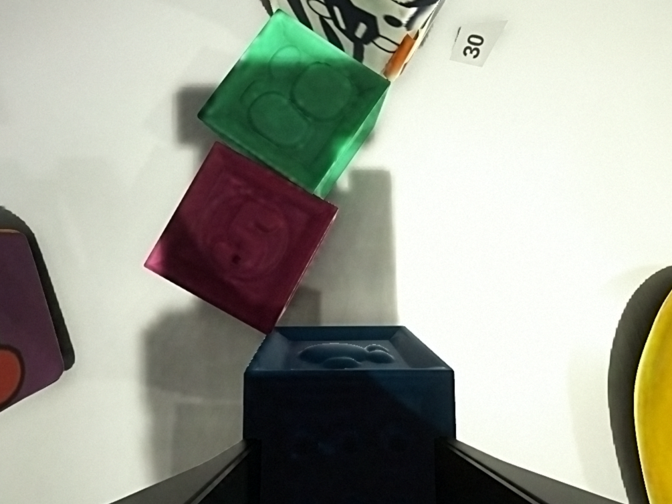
From the tips of the fingers, how far is it to the green block at (322, 112), in meters? -> 0.112 m, roughly.
How far forward of the tool tip is the pink block at (210, 250), along the tool axis, in meters? -> About 0.047 m along the axis.
Relative to the gripper, how far over to the left or right is the pink block at (210, 250), in meters? -> Approximately 0.049 m left.
In the gripper's own frame, where vertically is the pink block at (210, 250) compared with the gripper's line of pointing, in meters? -> 0.039 m up in the tool frame.
